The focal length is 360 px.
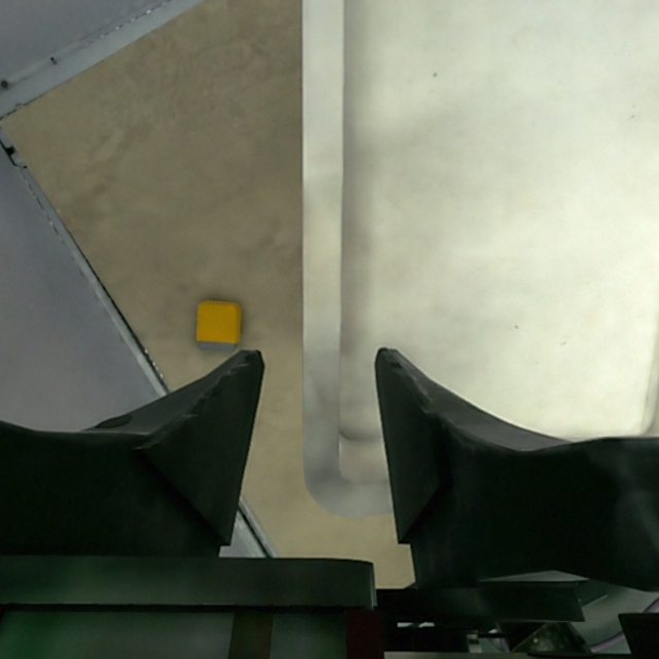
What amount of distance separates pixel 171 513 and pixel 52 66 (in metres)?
0.510

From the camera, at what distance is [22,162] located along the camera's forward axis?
1.308ft

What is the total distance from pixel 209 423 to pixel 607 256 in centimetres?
19.3

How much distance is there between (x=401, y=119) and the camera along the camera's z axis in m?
0.161

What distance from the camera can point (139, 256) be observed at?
0.400 metres

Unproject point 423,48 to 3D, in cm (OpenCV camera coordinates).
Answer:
(4.2, -12.5, 15.6)

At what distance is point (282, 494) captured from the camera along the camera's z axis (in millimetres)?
452

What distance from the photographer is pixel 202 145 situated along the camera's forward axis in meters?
0.382

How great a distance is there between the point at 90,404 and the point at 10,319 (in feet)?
0.345

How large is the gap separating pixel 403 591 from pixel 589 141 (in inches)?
7.80

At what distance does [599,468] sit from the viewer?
0.037 metres

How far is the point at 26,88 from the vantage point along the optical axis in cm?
38.5

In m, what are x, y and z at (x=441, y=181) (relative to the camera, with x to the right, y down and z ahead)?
(0.052, -0.069, 0.166)

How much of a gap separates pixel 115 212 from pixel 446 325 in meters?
0.379

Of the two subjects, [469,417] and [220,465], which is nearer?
[469,417]

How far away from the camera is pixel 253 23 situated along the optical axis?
363mm

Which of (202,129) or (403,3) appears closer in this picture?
(403,3)

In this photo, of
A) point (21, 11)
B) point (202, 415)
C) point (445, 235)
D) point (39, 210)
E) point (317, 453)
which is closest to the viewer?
point (202, 415)

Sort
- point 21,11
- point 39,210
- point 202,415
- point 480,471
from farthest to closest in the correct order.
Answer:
1. point 39,210
2. point 21,11
3. point 202,415
4. point 480,471

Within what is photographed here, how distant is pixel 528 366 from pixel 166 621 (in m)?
0.190

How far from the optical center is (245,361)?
5.25 inches

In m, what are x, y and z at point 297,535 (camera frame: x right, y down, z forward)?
(-0.039, 0.252, 0.462)

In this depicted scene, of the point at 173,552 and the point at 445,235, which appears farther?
the point at 445,235
